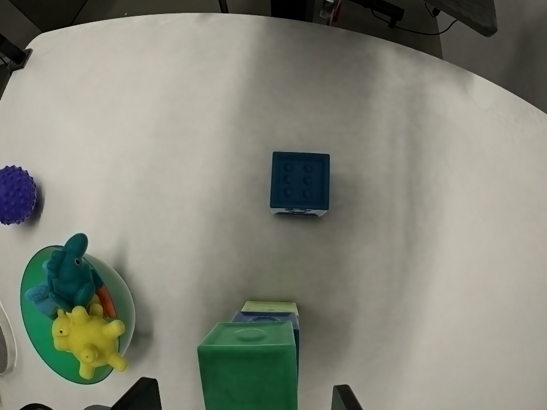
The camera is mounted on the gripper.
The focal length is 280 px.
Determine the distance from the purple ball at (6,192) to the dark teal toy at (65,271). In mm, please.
Around 192 millimeters.
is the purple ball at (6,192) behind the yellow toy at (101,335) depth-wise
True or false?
True.
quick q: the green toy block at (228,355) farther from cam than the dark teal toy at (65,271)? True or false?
False.
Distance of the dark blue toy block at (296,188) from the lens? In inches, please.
Estimated at 10.0 inches.
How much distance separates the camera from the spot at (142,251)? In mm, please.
That's 300 millimeters.
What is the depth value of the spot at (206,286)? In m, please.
The camera is 0.293 meters from the spot at (206,286).
